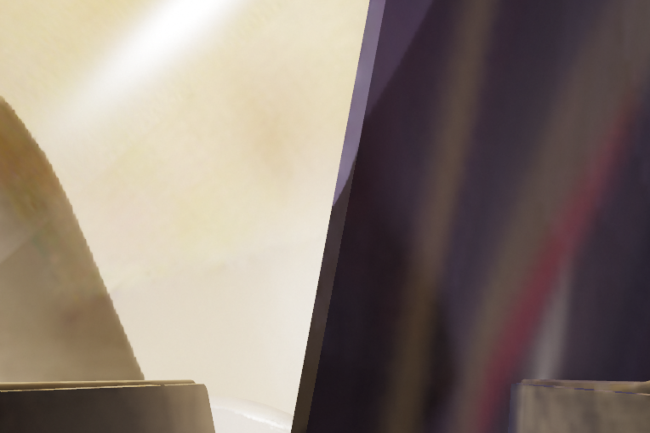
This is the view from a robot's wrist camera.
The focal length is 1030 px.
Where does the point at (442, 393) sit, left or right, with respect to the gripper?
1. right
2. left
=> 1
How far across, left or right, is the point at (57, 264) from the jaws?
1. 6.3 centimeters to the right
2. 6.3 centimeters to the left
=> 2
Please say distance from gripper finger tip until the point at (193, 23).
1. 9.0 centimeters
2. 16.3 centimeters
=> 1
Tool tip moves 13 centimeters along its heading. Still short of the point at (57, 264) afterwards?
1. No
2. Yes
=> 1
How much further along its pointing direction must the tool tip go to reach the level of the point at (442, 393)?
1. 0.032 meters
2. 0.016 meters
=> 2
